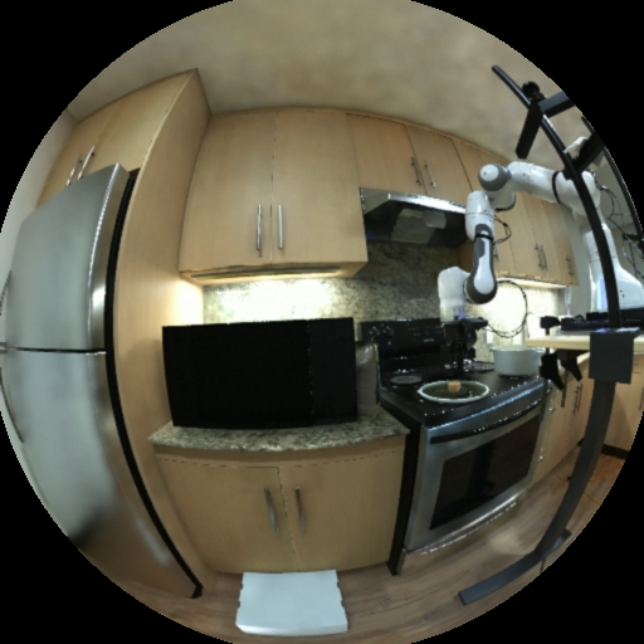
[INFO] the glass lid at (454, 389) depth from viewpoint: 65.1 cm
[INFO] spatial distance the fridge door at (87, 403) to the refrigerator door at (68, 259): 39.1 cm
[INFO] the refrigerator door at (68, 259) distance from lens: 33.6 cm
